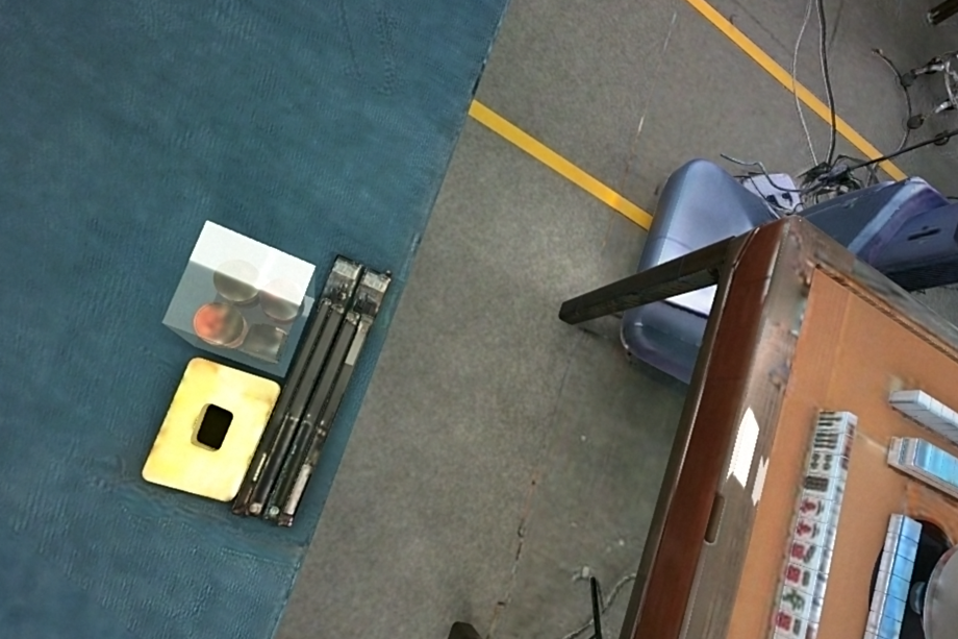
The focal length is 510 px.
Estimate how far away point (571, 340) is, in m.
1.496
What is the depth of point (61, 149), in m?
0.439
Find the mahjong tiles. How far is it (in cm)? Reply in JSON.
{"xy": [943, 468], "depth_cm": 83.8}
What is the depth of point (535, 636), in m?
1.402
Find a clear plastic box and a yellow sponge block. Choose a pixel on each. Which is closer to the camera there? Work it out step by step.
Clear plastic box: at (225, 277), depth ≈ 38.4 cm
Yellow sponge block: at (215, 407), depth ≈ 46.8 cm
Depths: 38.4 < 46.8
Answer: clear plastic box
